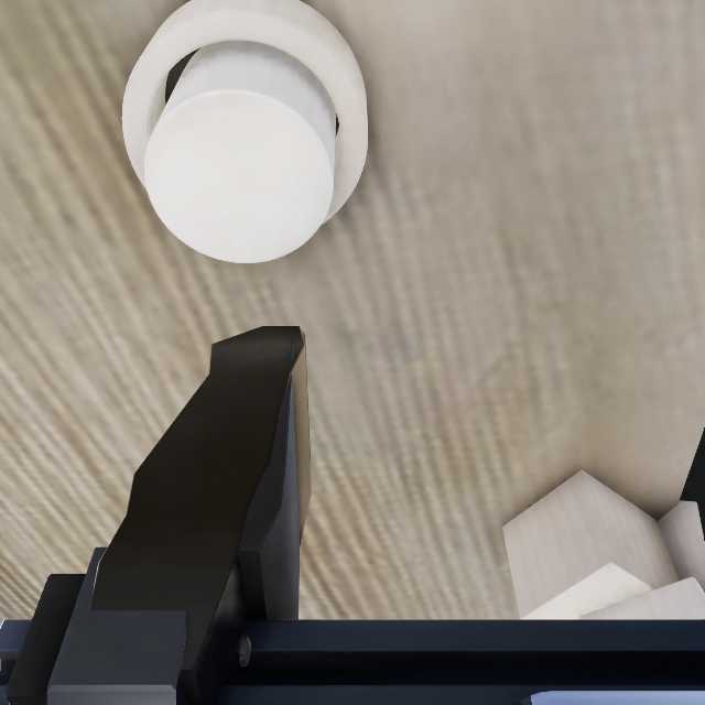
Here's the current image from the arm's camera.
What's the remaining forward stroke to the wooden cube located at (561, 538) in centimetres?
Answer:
5.1
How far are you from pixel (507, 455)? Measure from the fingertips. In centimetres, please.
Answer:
10.1
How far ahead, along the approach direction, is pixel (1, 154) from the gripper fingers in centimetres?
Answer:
6.4
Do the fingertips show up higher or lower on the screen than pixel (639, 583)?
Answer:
higher
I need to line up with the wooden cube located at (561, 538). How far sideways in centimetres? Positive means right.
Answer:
3.2
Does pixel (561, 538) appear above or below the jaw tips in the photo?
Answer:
below
